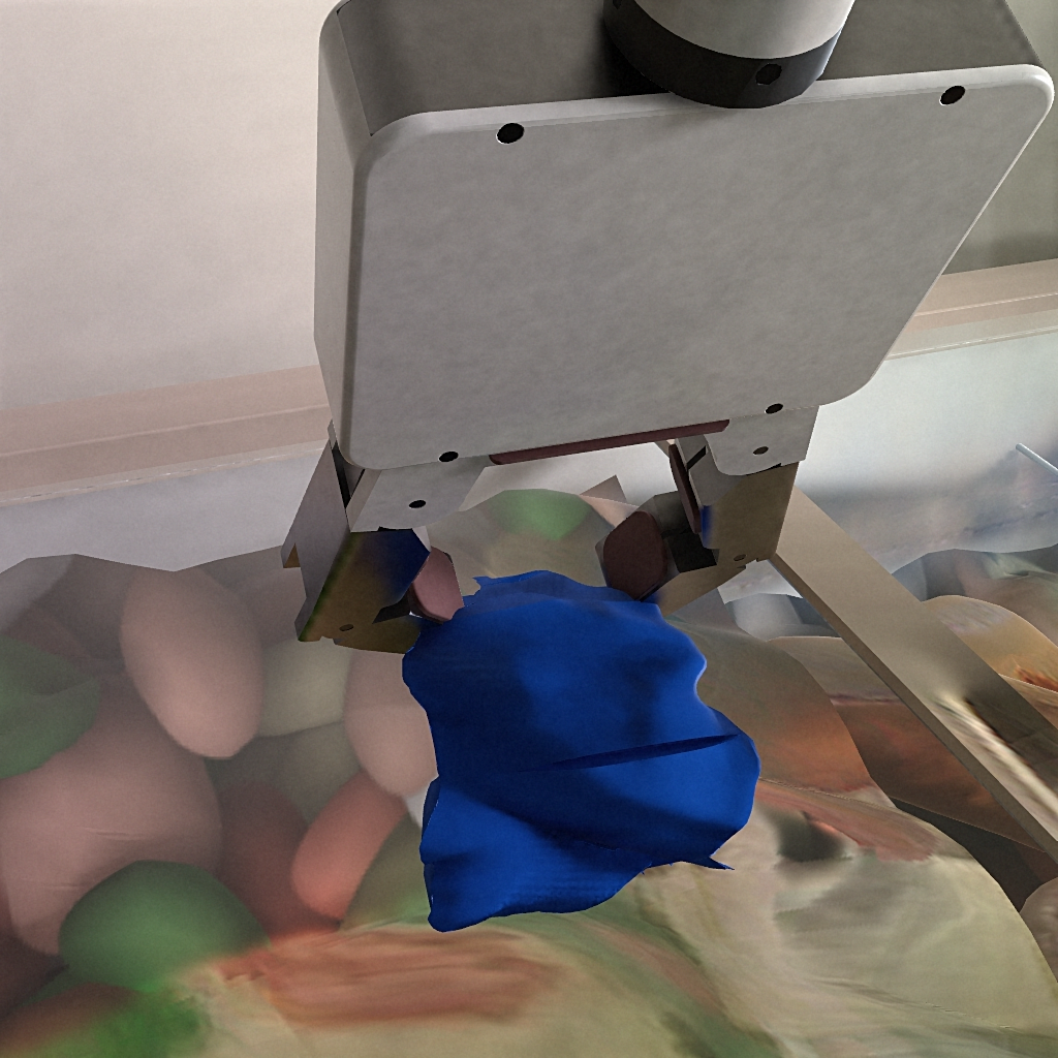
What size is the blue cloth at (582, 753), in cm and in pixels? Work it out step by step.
Actual size ≈ 12.3 cm
Endpoints: (560, 574), (601, 902)
Size in the image = √((601 - 560)² + (902 - 574)²) = 331 px
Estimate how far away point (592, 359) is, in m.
0.331
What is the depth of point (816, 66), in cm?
25.8
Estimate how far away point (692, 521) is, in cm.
45.3
